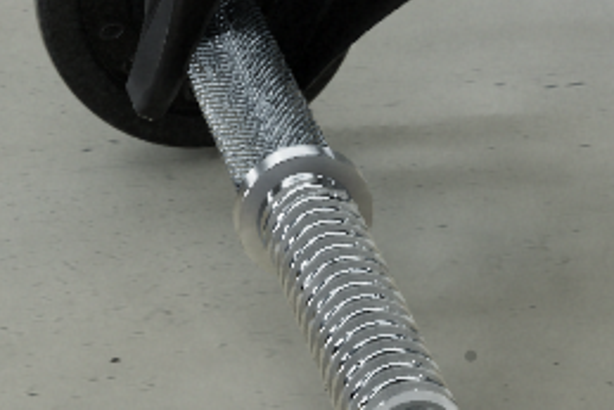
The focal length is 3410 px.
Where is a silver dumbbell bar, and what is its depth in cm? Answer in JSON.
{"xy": [368, 363], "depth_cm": 73.9}
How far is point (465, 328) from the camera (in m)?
0.826
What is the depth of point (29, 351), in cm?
82.1
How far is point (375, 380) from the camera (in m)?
0.733
